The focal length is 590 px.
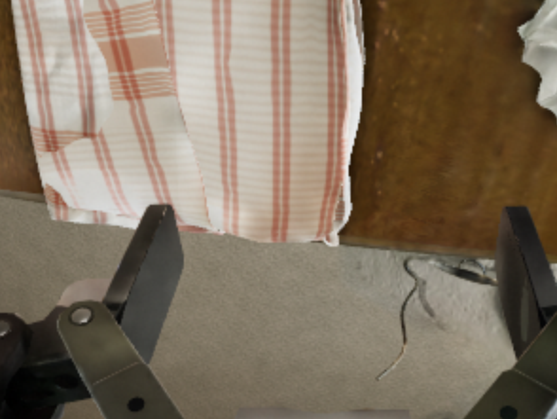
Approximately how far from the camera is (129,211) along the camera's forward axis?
14.75 inches

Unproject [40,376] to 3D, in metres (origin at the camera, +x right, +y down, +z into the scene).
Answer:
(-0.052, 0.036, 0.118)

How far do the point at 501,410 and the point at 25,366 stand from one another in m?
0.093

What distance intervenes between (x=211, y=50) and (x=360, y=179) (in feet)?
0.387

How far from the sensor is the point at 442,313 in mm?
1498

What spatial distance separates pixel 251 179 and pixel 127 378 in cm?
25.2

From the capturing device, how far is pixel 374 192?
0.357m

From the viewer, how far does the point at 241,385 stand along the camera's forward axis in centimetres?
174.8

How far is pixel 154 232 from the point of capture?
14.4 cm

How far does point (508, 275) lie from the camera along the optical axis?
0.443ft

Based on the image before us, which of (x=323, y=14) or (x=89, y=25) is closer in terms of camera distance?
(x=323, y=14)

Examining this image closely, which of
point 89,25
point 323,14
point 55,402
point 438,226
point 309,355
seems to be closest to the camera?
point 55,402

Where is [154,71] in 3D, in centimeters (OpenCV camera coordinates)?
(-6.9, -7.4, 31.4)

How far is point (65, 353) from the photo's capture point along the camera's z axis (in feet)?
0.385

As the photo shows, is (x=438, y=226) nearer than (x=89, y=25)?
No

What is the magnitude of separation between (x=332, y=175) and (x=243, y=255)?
3.673 ft

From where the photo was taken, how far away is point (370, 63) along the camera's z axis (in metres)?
0.308

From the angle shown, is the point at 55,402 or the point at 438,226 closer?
the point at 55,402

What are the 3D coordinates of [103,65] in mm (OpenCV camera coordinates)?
(-100, -78, 318)

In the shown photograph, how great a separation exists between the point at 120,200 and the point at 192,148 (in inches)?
2.55

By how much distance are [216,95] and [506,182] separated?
0.592 feet

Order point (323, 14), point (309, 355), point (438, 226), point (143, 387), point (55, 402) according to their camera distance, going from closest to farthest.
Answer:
point (143, 387) < point (55, 402) < point (323, 14) < point (438, 226) < point (309, 355)

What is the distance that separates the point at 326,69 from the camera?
30.2 cm
